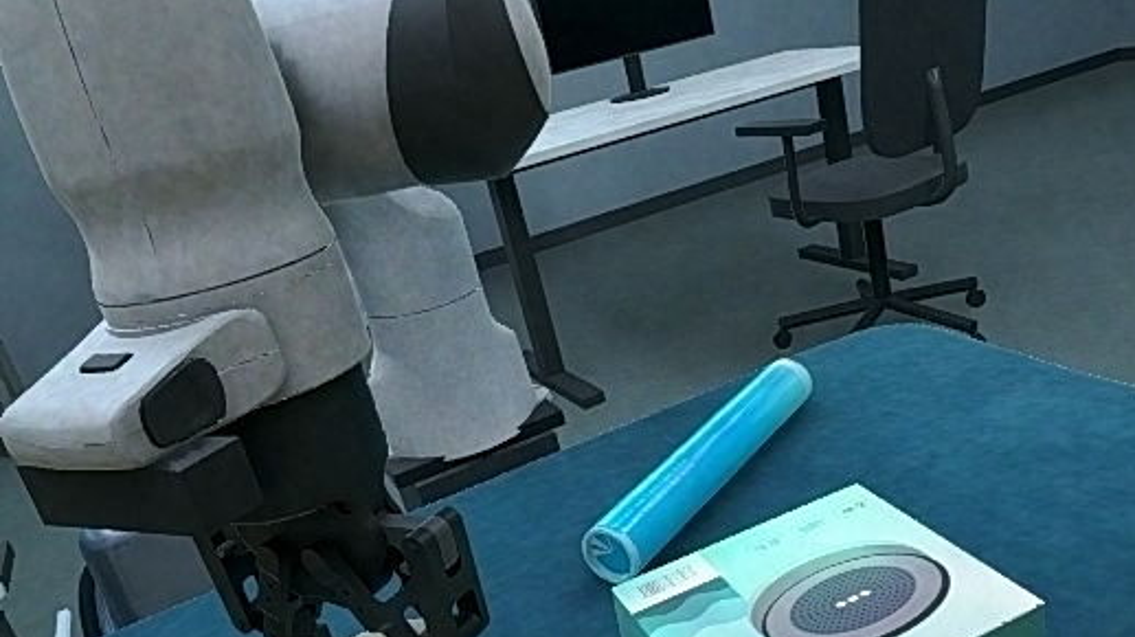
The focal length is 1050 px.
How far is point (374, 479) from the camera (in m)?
0.43
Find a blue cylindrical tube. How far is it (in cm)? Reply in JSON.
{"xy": [740, 420], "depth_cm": 85.3}
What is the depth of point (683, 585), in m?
0.57
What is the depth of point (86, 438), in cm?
33.8
